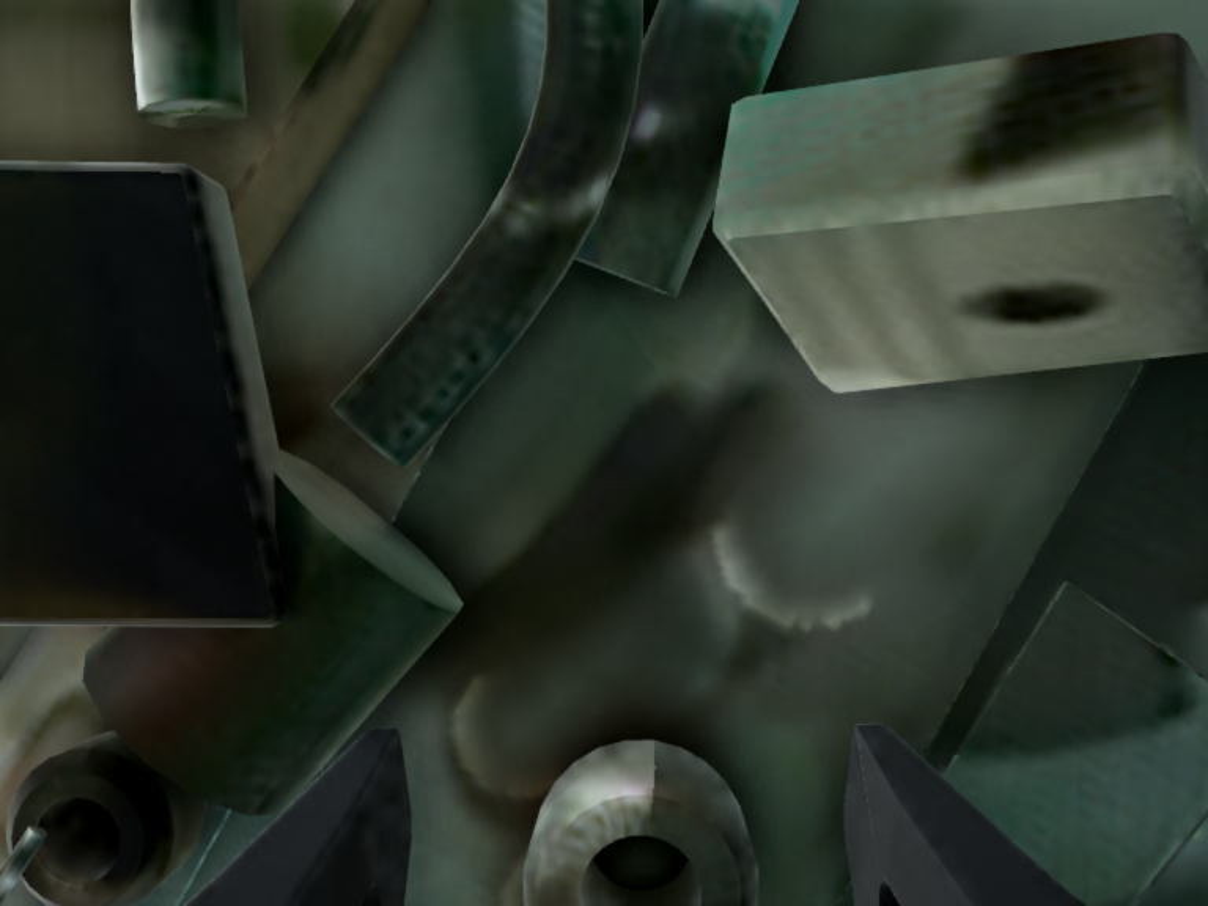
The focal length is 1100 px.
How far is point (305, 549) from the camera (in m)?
0.102
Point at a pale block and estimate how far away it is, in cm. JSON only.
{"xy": [883, 181], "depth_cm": 8.8}
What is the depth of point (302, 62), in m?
0.110
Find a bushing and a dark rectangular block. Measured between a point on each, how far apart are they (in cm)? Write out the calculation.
Bushing: at (567, 829), depth ≈ 10.9 cm
Dark rectangular block: at (172, 389), depth ≈ 9.8 cm
Difference across the image ≈ 5.5 cm
Depth difference = 10.9 - 9.8 = 1.1 cm
Distance = √(difference across the image² + depth difference²) = √(5.5² + 1.1²) = 5.6 cm
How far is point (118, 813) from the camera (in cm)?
11.3
